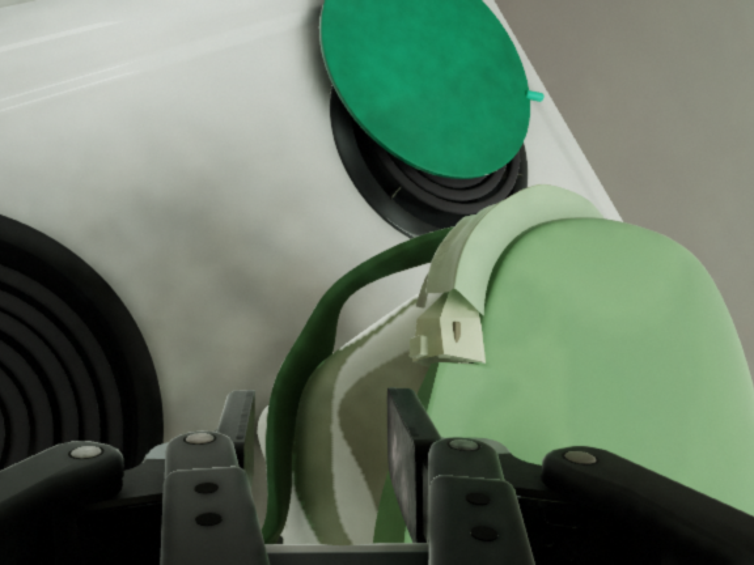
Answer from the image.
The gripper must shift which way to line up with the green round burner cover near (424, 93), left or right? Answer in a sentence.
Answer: Compared with the jaws, the green round burner cover near (424, 93) is off to the right.
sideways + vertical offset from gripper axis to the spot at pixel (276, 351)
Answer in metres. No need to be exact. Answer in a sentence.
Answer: In the tool frame, pointing the fingers straight at the spot at pixel (276, 351) calls for a shift of 0.02m to the left and 0.04m down.
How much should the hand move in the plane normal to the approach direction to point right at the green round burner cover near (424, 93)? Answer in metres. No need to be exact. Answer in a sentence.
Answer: The alignment correction needed for the green round burner cover near (424, 93) in the end effector's frame is 0.09m to the right and 0.13m up.
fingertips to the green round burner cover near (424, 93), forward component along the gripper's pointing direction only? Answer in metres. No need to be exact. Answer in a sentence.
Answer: Along the tool axis, the green round burner cover near (424, 93) sits beyond the tool tip by 0.37m.
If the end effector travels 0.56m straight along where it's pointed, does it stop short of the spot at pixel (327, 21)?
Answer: No.
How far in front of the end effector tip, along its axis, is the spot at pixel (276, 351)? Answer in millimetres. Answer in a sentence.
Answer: The approach depth from the fingertips to the spot at pixel (276, 351) is about 267mm.
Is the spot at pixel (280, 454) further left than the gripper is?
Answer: Yes.
